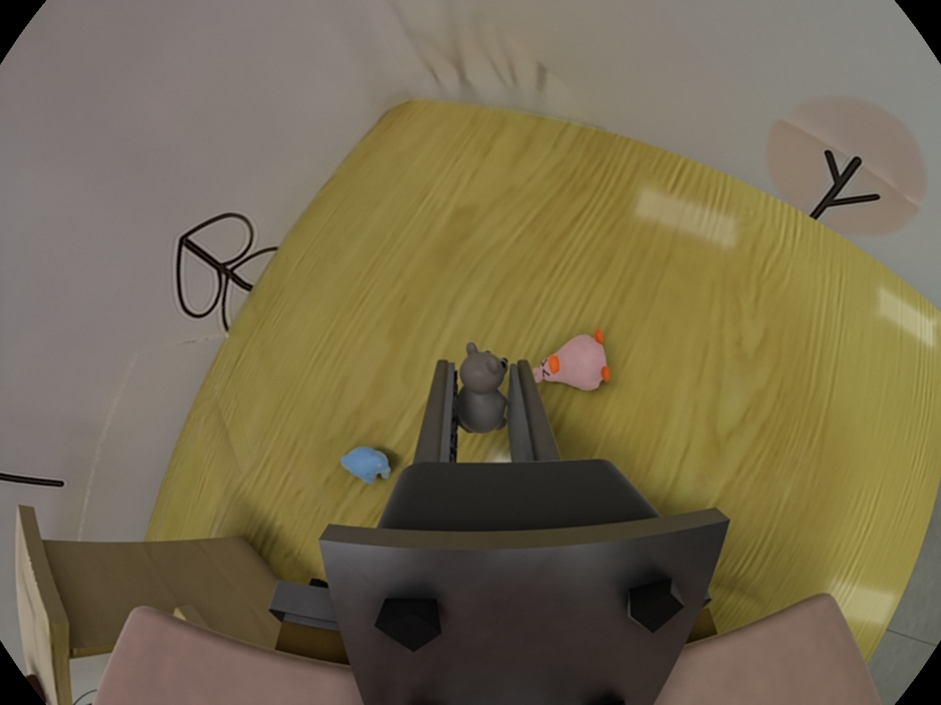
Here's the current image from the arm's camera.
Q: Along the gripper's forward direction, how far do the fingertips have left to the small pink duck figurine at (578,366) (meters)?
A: 0.035 meters
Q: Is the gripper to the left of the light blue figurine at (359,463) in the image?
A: No
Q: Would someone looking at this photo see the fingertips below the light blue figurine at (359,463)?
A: No
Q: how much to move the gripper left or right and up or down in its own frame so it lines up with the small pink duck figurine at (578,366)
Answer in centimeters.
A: Right 4.6 centimeters / down 1.2 centimeters
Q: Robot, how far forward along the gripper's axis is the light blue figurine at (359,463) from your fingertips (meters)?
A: 0.018 meters
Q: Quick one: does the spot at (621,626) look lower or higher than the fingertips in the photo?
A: Lower
